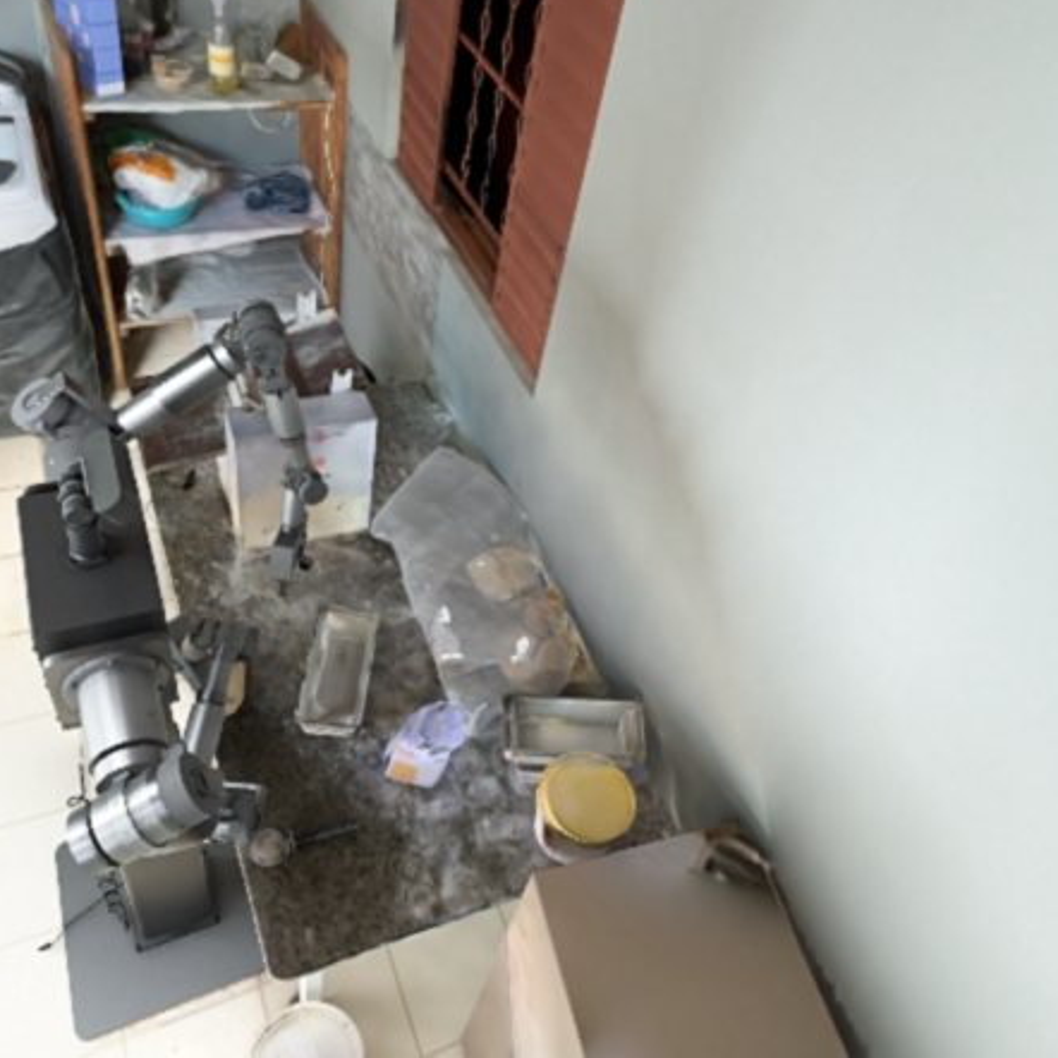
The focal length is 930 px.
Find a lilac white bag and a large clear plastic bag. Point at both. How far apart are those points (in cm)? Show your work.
Lilac white bag: pixel (408, 759), depth ≈ 184.4 cm
Large clear plastic bag: pixel (491, 625), depth ≈ 209.5 cm
Offset across the image ≈ 26.9 cm
Depth offset = 209.5 − 184.4 = 25.1 cm
Distance = √(offset across the image² + depth offset²) = √(26.9² + 25.1²) = 36.8 cm
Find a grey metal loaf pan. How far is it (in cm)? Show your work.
Pixel: (343, 683)
Edges: (306, 665), (368, 675)
Span in pixels = √((368 − 306)² + (675 − 665)²) = 63 px
Actual span ≈ 13.3 cm
Distance = focal length × actual span / span in pixels = 930 × 13.3 / 63 = 196.3 cm
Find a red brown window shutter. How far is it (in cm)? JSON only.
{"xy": [558, 128], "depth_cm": 195.4}
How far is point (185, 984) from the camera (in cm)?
219.6
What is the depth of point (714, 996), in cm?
150.2
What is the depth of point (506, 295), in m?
2.338
